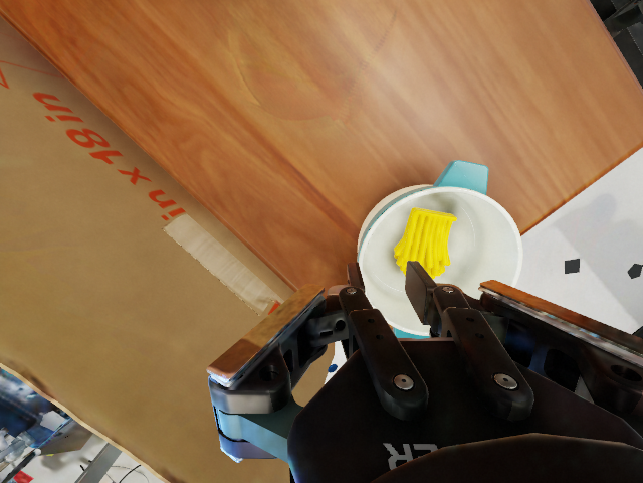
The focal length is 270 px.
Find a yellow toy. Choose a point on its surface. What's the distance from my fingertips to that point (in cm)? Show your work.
Where the fingertips would meet: pixel (382, 275), depth: about 16.9 cm
Yellow toy: pixel (418, 232), depth: about 23.9 cm
Forward = object depth - fingertip depth = 23.9 - 16.9 = 7.0 cm
Right of the fingertips: about 4.9 cm
Down from the fingertips: about -2.9 cm
Distance = sqrt(forward^2 + right^2 + down^2) = sqrt(7.0^2 + 4.9^2 + (-2.9)^2) = 9.0 cm
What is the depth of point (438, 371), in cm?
8.0
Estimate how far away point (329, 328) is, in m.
0.118
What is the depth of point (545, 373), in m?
0.098
